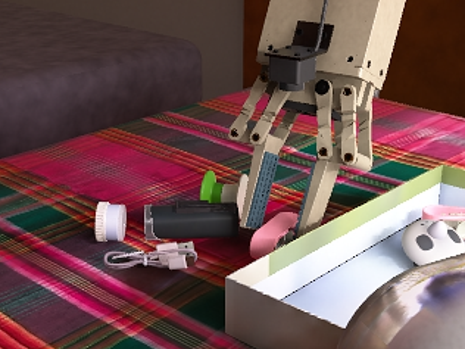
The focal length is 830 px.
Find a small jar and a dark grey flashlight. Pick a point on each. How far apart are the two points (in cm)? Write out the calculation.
Small jar: at (116, 224), depth ≈ 59.2 cm
Dark grey flashlight: at (174, 227), depth ≈ 59.9 cm
Gap across the image ≈ 4.0 cm
Depth gap = 59.9 - 59.2 = 0.7 cm
Total distance = √(gap across the image² + depth gap²) = √(4.0² + 0.7²) = 4.1 cm
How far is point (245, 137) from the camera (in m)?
0.59
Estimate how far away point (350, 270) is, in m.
0.56
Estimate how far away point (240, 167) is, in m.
0.75
